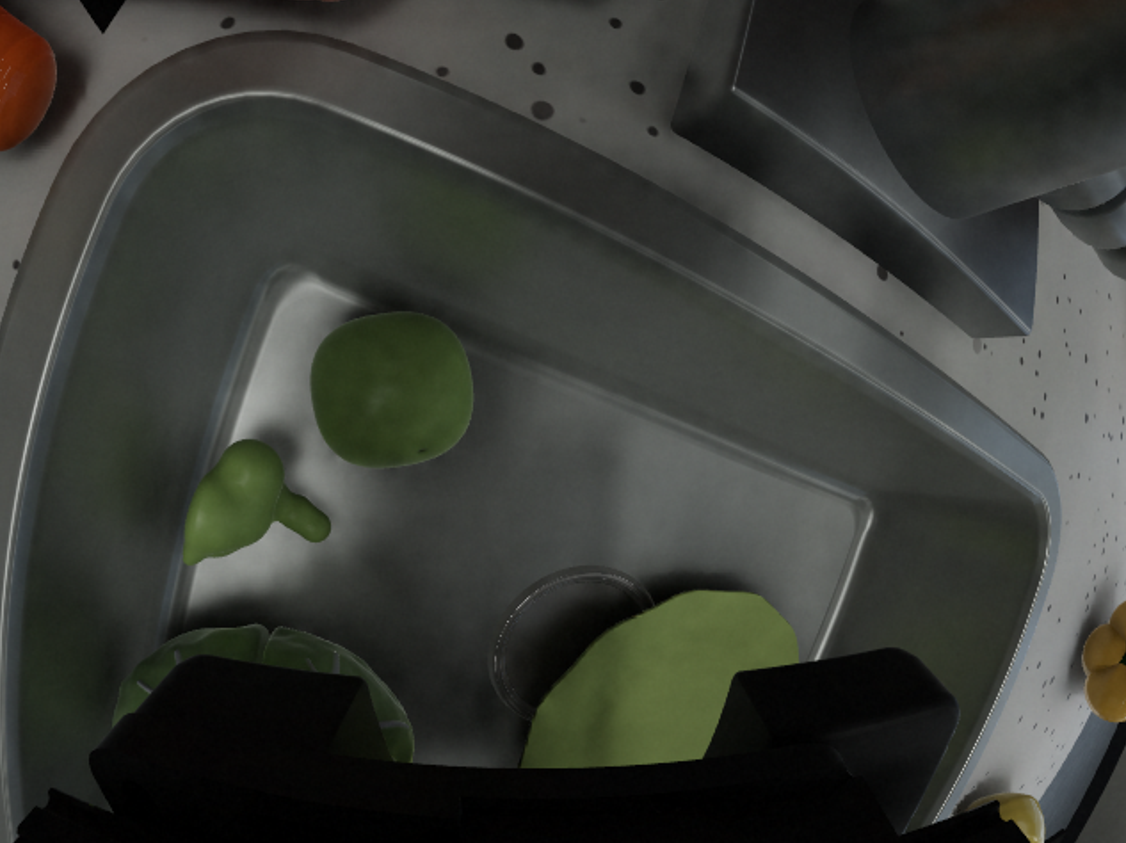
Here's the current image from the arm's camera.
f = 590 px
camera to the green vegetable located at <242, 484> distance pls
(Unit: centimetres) 11.2
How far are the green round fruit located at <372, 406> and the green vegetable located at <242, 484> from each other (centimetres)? 3.5
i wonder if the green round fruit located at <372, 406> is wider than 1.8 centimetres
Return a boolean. True
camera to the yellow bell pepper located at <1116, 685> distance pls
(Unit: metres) 0.117
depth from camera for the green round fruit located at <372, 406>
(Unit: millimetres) 108
